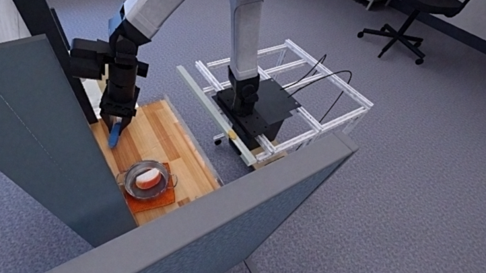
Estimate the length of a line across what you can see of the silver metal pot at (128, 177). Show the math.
Physical size ≈ 9.8 cm
Edge pixels: (128, 192), (166, 166)
Size in pixels = √((166 - 128)² + (192 - 166)²) = 46 px
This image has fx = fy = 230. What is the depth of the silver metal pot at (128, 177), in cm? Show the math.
Distance from the camera = focal length · physical size / size in pixels = 230 · 9.8 / 46 = 49.0 cm
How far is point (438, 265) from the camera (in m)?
1.09
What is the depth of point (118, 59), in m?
0.43
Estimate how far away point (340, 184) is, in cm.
131.3
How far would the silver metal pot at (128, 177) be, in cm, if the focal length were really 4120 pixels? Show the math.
Distance from the camera = focal length · physical size / size in pixels = 4120 · 9.8 / 46 = 877.7 cm
